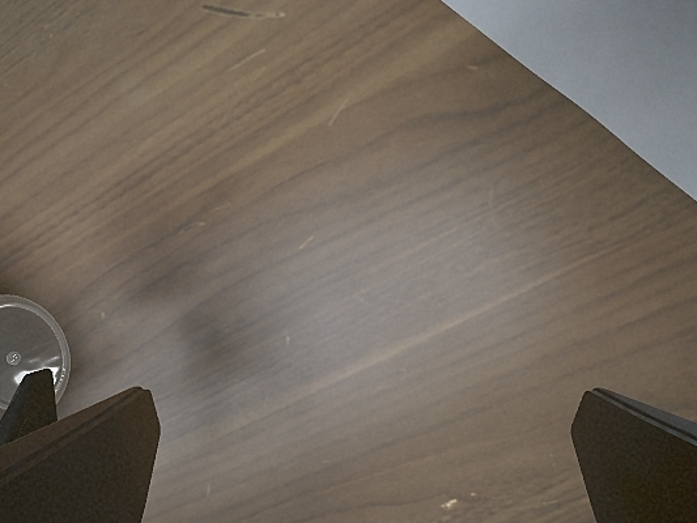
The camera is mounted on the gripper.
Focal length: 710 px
What's the extra depth of the surface at [608, 328] beyond the surface at [590, 442]?
19.5 cm

What's the extra depth of the surface at [200, 373] beyond the surface at [583, 60]?
5.4 cm

Report the depth value at the surface at [361, 94].
30.8 cm

